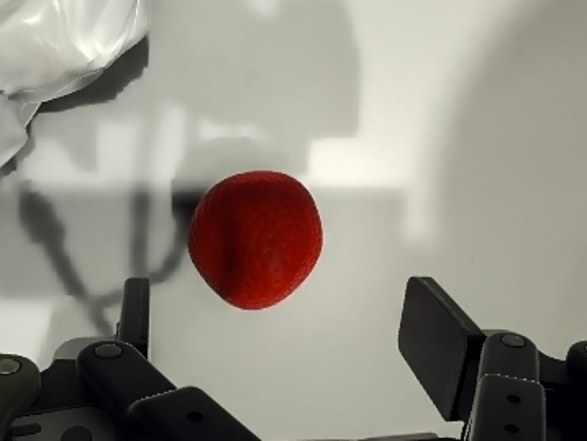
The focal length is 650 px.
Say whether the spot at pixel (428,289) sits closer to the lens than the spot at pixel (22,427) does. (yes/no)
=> no
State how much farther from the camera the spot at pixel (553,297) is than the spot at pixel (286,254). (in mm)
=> The depth gap between the spot at pixel (286,254) and the farther spot at pixel (553,297) is 85 millimeters.
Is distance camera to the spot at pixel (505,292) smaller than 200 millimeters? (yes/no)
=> no
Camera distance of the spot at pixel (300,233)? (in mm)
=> Looking through the camera, the spot at pixel (300,233) is about 200 millimeters away.
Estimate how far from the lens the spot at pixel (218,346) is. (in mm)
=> From the lens, the spot at pixel (218,346) is about 255 millimeters away.
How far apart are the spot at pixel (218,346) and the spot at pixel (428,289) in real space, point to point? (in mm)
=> Going straight from the spot at pixel (218,346) to the spot at pixel (428,289) covers 118 millimeters.
